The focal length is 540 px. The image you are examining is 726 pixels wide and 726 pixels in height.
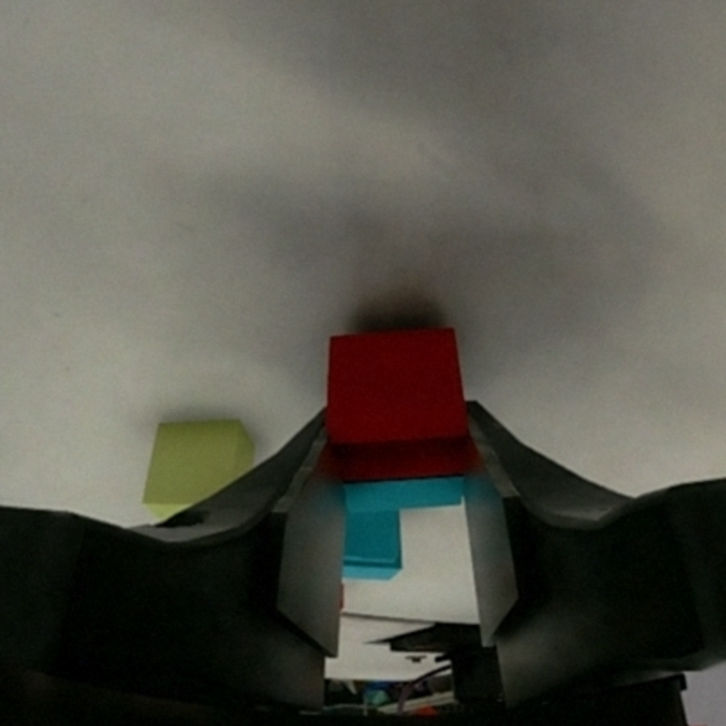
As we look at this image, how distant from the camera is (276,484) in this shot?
0.089 meters

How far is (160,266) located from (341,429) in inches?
2.36

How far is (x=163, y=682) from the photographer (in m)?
0.041

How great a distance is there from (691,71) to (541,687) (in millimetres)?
115

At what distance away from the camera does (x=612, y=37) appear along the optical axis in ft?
0.259

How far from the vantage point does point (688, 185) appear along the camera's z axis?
0.339 ft

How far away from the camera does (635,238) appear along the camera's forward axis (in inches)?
4.60

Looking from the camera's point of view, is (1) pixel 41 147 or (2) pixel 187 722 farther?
(1) pixel 41 147

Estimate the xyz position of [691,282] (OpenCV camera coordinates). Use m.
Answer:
(0.090, -0.022, 0.127)

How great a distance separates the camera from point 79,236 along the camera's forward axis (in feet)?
0.384

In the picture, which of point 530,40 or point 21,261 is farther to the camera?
point 21,261

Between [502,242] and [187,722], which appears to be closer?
[187,722]

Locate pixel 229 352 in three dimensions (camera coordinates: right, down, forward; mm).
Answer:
(-39, -3, 152)

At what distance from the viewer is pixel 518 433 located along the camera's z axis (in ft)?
0.619

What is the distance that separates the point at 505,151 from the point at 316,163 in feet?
0.127

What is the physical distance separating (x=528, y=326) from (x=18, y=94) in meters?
0.139

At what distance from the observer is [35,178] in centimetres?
10.3
